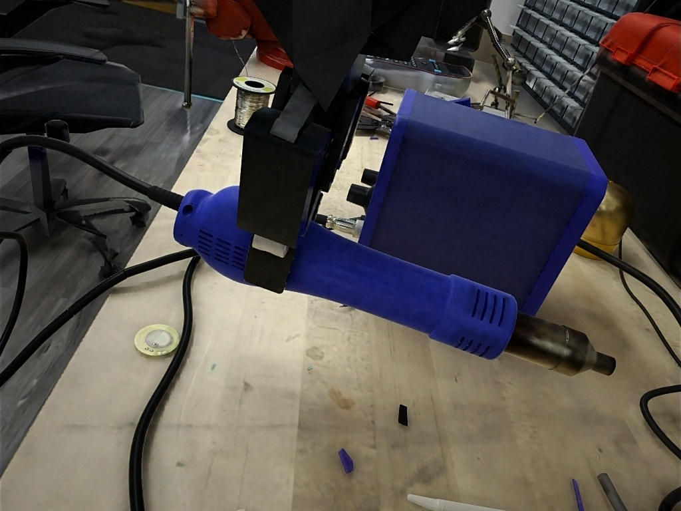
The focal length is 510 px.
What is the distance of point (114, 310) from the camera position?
33.9cm

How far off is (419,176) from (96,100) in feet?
5.088

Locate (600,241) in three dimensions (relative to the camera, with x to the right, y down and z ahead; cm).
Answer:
(27.3, -1.5, 53.9)

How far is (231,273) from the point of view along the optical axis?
0.276 metres

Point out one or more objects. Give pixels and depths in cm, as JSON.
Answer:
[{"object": "black cable", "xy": [101, 290], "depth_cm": 34.7}, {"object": "heat gun", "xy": [332, 265], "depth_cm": 26.1}]

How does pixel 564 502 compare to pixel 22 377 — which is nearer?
pixel 564 502

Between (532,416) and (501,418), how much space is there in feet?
0.080

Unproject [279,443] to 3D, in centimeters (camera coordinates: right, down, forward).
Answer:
(-3.4, 10.5, 28.6)

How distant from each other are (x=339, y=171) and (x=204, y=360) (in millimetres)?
326

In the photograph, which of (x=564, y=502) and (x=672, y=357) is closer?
(x=564, y=502)

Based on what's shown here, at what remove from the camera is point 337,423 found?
0.305m

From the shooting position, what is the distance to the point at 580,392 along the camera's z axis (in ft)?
1.233

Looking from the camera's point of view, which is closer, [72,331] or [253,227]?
[253,227]

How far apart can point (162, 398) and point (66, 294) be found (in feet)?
5.013

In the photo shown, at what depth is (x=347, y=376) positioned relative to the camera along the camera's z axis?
0.337 metres

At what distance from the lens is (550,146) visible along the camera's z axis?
37.5cm

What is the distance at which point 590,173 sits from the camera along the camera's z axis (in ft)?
1.130

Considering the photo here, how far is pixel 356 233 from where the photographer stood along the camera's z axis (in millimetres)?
429
